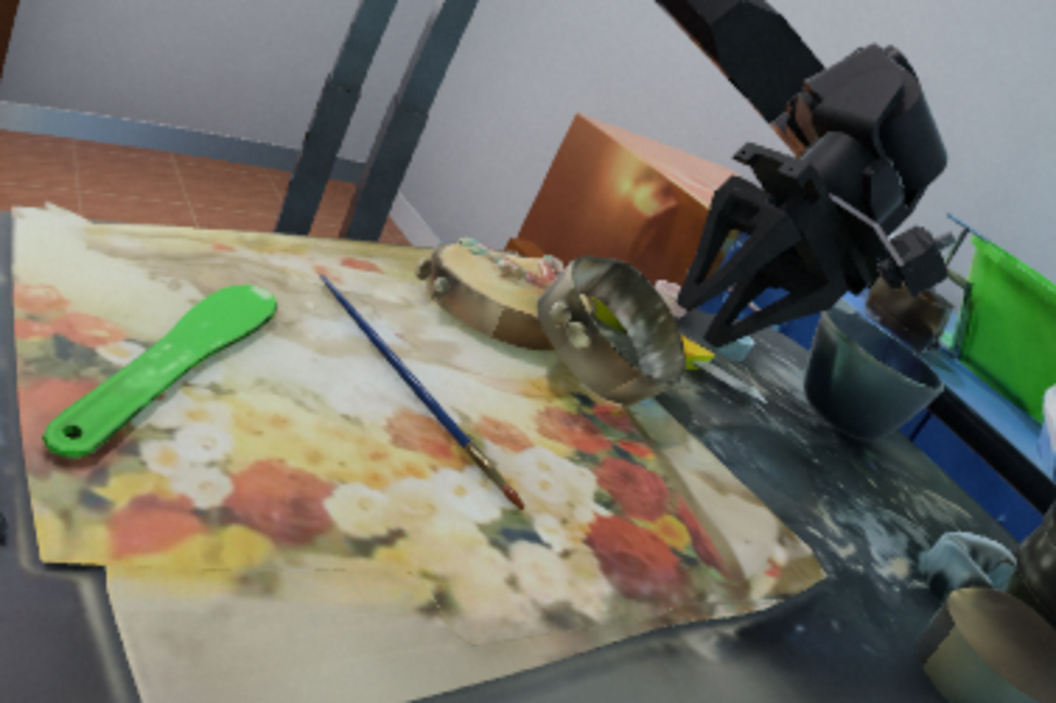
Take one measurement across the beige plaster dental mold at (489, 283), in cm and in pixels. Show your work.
True size ≈ 5.0 cm
Opposite edges: (479, 333), (497, 249)
Size in the image = √((497 - 479)² + (333 - 249)²) = 86 px
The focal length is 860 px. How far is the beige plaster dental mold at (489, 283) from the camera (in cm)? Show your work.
Depth = focal length · true size / size in the image = 860 · 5.0 / 86 = 50.0 cm
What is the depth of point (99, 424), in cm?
26.5
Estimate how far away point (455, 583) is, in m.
0.300
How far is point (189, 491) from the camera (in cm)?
27.0
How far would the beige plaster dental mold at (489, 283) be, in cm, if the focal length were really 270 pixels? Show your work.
Depth = focal length · true size / size in the image = 270 · 5.0 / 86 = 15.7 cm
